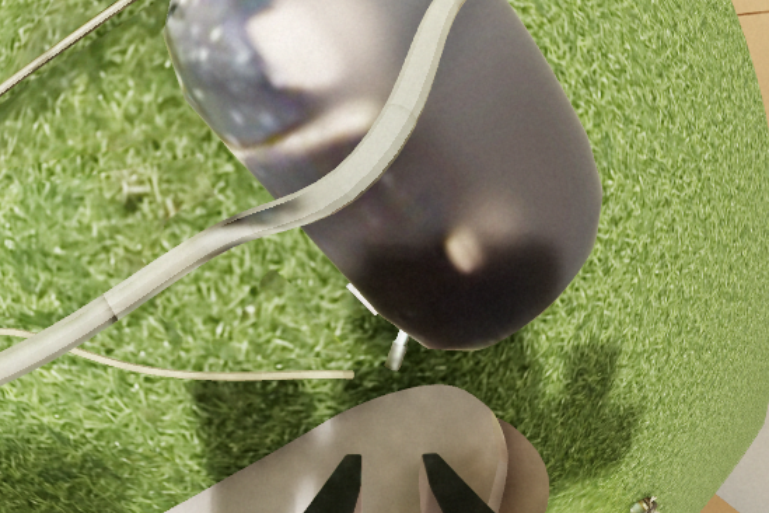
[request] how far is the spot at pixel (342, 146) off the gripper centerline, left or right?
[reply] Something like 0.012 metres to the left.
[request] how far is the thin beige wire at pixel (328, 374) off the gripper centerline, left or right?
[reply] Something like 0.021 metres to the left.
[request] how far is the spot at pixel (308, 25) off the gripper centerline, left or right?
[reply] Something like 0.020 metres to the left.
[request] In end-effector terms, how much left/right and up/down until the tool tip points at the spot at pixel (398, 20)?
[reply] Shift it 0.001 metres to the right and 0.111 metres up.
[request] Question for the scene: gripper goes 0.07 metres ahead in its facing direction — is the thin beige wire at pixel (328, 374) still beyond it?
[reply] No
